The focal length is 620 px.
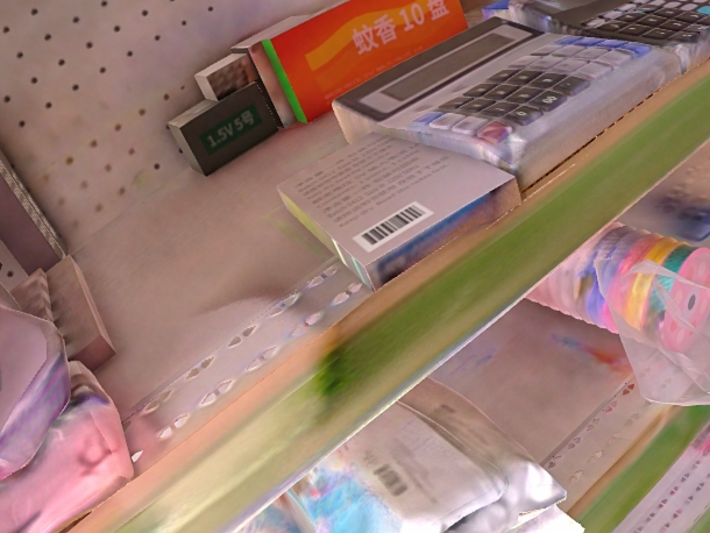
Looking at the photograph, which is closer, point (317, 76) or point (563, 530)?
point (563, 530)

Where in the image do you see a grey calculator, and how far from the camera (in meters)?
(537, 76), 0.344 meters

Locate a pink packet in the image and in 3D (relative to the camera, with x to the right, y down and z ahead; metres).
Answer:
[18, 507], at (-0.151, 0.100, 0.230)

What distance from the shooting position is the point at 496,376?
0.59 metres

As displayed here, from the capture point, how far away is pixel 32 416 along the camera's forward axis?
9.33 inches

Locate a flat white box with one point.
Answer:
[380, 185]

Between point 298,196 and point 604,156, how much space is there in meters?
0.17

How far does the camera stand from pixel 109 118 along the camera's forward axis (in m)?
0.50

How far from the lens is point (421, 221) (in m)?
0.28

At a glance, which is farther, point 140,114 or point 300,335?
point 140,114

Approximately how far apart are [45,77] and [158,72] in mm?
99

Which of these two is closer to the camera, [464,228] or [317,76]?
[464,228]

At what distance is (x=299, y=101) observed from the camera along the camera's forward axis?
0.50 m

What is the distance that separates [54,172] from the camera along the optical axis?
19.06 inches

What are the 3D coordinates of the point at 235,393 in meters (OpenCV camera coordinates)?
(-0.051, 0.053, 0.255)

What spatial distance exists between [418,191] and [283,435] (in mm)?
133

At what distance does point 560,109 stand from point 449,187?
8.0 centimetres

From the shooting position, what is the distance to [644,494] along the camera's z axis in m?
0.44

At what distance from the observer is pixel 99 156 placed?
19.74 inches

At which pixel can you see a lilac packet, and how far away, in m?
(19,382), 0.249 m

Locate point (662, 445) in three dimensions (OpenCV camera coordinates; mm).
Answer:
(254, 145, 451)
